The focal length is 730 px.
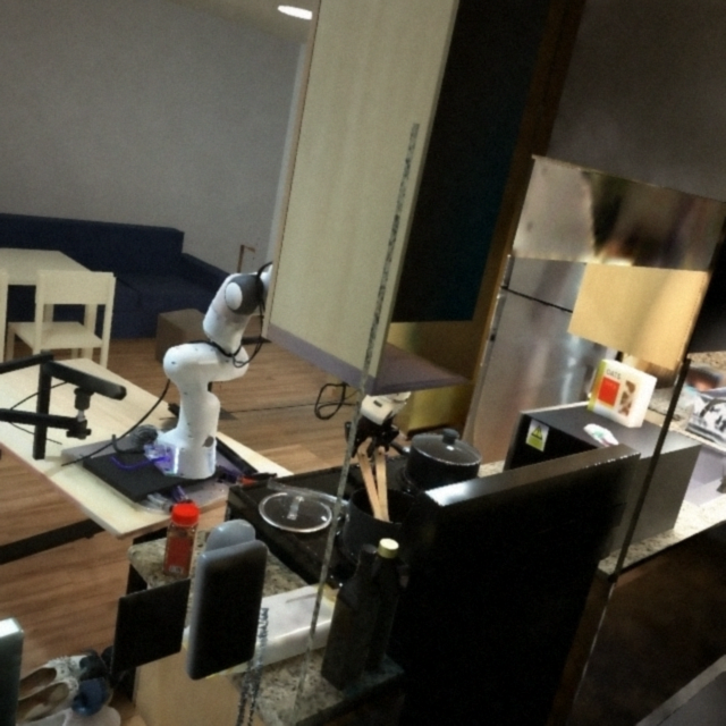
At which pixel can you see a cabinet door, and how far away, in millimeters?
[301,110], 1174 millimeters

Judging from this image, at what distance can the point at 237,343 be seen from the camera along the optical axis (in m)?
2.02

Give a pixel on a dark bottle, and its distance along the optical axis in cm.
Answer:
[363, 611], 126.8 cm

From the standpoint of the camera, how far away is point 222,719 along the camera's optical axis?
4.715ft

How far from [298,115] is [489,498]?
30.86 inches

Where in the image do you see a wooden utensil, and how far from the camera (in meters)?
(370, 483), 1.720 meters

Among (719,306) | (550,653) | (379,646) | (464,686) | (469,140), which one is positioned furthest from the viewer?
(550,653)

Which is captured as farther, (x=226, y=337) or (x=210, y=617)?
(x=226, y=337)

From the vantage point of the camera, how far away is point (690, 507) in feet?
8.09

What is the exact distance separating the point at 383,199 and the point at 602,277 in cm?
102.3

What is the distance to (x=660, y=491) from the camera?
2110mm

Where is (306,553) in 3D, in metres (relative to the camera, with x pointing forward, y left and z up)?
(1.613, 0.124, -0.419)

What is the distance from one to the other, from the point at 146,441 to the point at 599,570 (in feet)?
4.55

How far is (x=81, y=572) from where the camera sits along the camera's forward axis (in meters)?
2.88

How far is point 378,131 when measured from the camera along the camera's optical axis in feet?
3.44

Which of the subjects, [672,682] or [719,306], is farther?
[672,682]

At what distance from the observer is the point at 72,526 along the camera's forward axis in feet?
9.87

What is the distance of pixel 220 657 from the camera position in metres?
1.01

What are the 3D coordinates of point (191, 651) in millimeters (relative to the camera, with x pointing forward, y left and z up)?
(982, 231, -388)

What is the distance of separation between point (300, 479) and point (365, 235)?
40.59 inches
